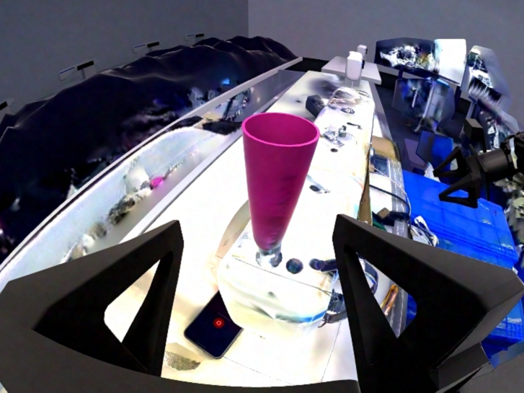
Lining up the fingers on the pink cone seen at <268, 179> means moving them 0.5 centimeters to the right and 1.8 centimeters up.
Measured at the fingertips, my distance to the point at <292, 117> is 6.1 centimeters.
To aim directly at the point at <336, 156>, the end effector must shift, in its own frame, down.
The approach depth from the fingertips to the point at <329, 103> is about 39.2 centimeters.
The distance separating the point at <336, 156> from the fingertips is 21.9 centimeters.
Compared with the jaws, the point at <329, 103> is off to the right.
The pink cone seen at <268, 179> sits 10.7 centimeters from the camera.
